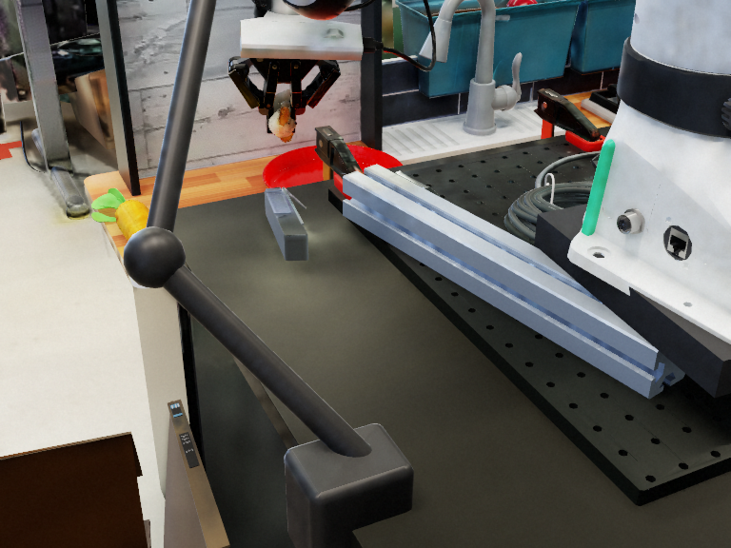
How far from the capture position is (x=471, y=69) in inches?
55.28

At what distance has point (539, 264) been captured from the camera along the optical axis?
2.355 ft

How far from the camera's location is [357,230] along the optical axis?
0.868 meters

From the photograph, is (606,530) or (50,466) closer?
(606,530)

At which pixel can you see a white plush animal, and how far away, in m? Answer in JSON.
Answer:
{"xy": [281, 121], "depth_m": 1.193}

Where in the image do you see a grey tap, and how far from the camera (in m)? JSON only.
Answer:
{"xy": [485, 27], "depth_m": 1.333}

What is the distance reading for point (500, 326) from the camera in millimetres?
716

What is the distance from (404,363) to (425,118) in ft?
2.668

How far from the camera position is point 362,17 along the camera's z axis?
129.4 centimetres

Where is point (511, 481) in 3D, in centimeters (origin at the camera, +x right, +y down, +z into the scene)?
(8.9, 12.7, 59.3)

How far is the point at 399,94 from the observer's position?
141.2 centimetres

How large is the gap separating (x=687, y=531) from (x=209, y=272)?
0.424m

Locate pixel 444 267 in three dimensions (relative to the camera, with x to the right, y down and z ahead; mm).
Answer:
(63, -5, 769)

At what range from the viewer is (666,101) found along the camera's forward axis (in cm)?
61.0

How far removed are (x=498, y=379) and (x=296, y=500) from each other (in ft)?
0.612

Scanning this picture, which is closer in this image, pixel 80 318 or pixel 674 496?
pixel 674 496

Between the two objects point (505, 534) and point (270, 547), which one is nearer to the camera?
point (505, 534)

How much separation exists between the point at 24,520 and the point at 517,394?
0.766 m

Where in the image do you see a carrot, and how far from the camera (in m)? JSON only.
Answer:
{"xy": [125, 217], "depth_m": 1.109}

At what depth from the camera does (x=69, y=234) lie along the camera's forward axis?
235.0 cm
